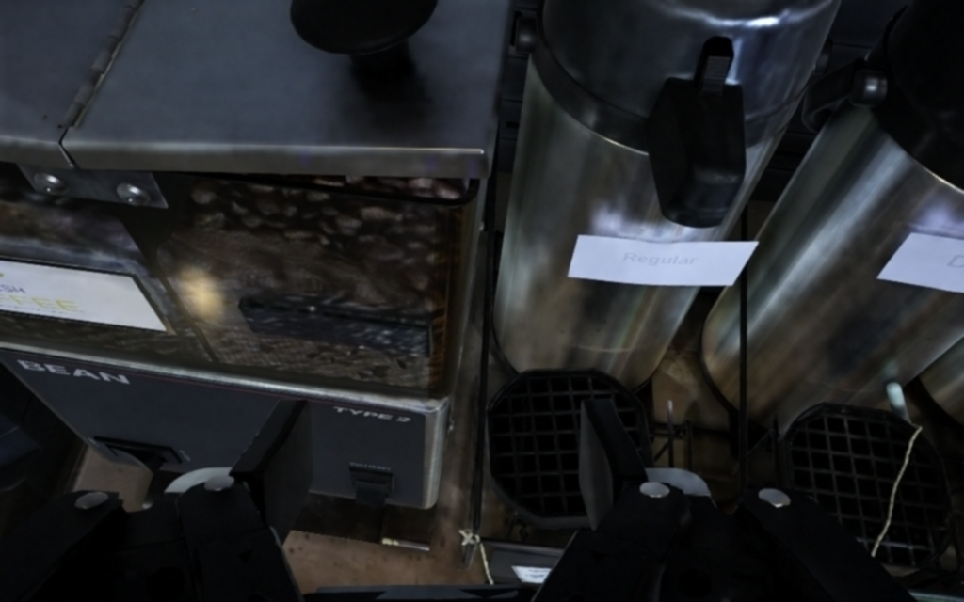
Sideways, where's the drip tray located at (534, 521) compared to the fingertips?
(A) 1.6 inches left (B) 1.6 inches right
Answer: B
How far forward must the end effector still travel before its fingertips come level with the drip tray located at (534, 521)?
(A) 6.8 inches (B) 9.6 inches
Answer: B
If we only count the gripper's forward direction, how far is the drip tray grid located at (883, 522) from the fingertips?
(A) 15.0 inches (B) 9.9 inches
Answer: B
Where does the drip tray grid located at (883, 522) sit laterally compared with the fingertips?
(A) 10.2 inches right (B) 10.2 inches left
Answer: A
